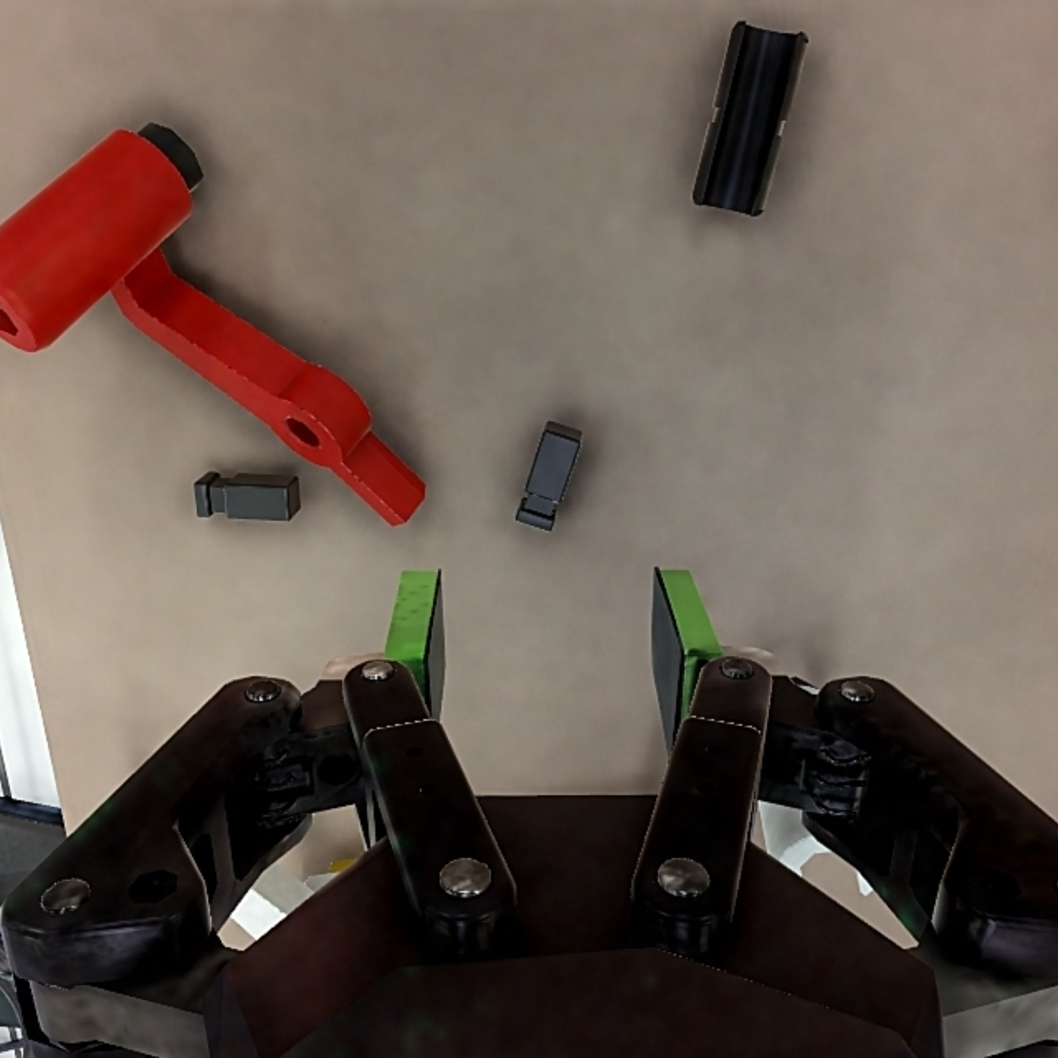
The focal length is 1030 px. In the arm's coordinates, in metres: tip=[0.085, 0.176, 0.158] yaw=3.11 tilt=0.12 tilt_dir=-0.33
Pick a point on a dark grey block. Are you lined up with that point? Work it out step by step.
Dark grey block: pixel (557, 468)
Where the gripper would land: (570, 493)
Gap right in the image ≈ -0.002 m
Gap up in the image ≈ 0.011 m
Image right, in the arm's axes = (cos(yaw), sin(yaw)) = (cos(3.11), sin(3.11)) = (-1.000, 0.032)
Image up, in the arm's axes = (-sin(yaw), cos(yaw)) = (-0.032, -1.000)
Move = gap right · image right + gap up · image up = -0.002 · (-1.000, 0.032) + 0.011 · (-0.032, -1.000) = (0.002, -0.011) m
New position = tip + move = (0.085, 0.176) + (0.002, -0.011) = (0.087, 0.165) m
Length of the move = √(0.002² + (-0.011)²) = 0.011 m
Lined up (within 0.02 m)? 0.011 < 0.02, so yes
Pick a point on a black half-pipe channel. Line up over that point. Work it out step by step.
Black half-pipe channel: pixel (729, 144)
Where the gripper would land: (570, 493)
Gap right in the image ≈ 0.037 m
Gap up in the image ≈ 0.092 m
Image right, in the arm's axes = (cos(yaw), sin(yaw)) = (cos(3.11), sin(3.11)) = (-1.000, 0.032)
Image up, in the arm's axes = (-sin(yaw), cos(yaw)) = (-0.032, -1.000)
Move = gap right · image right + gap up · image up = 0.037 · (-1.000, 0.032) + 0.092 · (-0.032, -1.000) = (-0.040, -0.091) m
New position = tip + move = (0.085, 0.176) + (-0.040, -0.091) = (0.045, 0.085) m
Length of the move = √((-0.040)² + (-0.091)²) = 0.099 m
Lined up before moving (within 0.02 m)? 0.099 ≥ 0.02, so no
